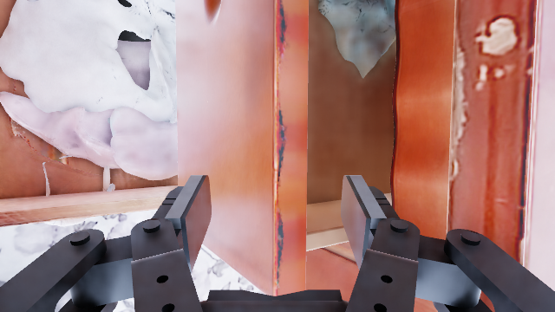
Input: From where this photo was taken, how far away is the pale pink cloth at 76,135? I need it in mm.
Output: 310
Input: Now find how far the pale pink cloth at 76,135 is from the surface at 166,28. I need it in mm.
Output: 131
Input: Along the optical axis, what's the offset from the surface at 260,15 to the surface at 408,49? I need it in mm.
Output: 25
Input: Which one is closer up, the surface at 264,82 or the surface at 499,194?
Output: surface at 499,194
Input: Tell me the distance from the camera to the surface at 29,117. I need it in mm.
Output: 294
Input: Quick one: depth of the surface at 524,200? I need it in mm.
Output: 115
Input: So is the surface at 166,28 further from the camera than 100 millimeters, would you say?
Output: yes
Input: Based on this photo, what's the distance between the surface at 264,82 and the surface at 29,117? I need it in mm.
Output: 254
